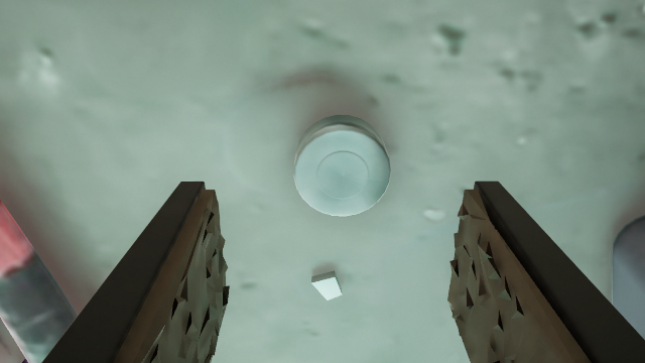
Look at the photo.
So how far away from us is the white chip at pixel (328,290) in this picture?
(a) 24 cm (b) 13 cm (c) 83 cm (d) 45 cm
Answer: b
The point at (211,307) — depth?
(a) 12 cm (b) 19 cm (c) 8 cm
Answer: c
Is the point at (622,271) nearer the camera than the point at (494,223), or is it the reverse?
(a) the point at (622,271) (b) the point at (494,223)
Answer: b
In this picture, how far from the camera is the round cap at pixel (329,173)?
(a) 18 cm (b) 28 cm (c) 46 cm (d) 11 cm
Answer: d
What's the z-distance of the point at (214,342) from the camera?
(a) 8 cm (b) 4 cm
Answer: a
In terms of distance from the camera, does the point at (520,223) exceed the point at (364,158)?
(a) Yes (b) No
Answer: b
